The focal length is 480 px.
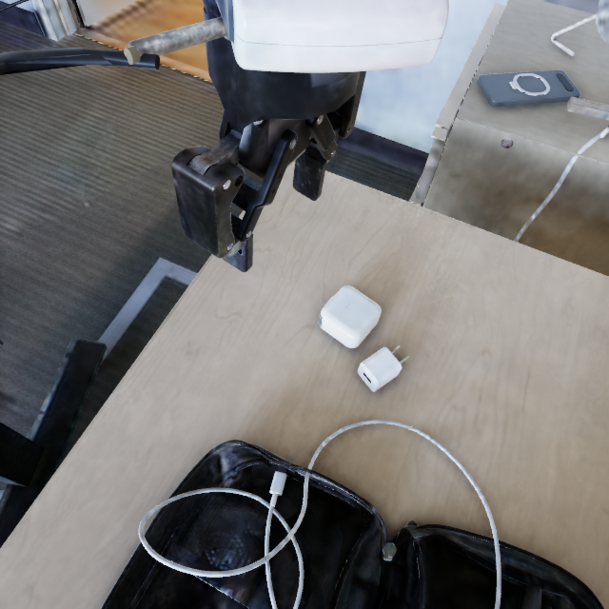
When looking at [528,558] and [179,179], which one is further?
[528,558]

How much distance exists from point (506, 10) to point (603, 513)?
834 millimetres

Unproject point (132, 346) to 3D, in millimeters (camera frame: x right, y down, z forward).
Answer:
(-448, 110, 1252)

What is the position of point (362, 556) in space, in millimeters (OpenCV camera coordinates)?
(42, 186, 354)

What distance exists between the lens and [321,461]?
399 millimetres

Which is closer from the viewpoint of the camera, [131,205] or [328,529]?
[328,529]

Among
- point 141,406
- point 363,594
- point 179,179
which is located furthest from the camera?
point 141,406

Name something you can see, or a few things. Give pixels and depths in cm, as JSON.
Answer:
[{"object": "small white charger", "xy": [389, 367], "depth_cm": 41.6}, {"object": "white charging cable", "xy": [278, 481], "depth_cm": 36.9}, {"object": "phone", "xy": [539, 88], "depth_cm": 71.1}]

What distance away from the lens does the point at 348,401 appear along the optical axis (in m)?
0.427

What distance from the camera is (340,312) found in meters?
0.438

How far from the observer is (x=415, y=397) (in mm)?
431

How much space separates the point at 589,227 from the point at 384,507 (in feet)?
1.900

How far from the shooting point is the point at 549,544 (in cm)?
37.5

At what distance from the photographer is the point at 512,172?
2.340 feet

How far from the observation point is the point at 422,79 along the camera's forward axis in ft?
4.468

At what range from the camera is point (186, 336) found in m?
0.452

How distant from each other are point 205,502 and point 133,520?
0.187 feet

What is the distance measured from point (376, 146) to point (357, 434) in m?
1.374
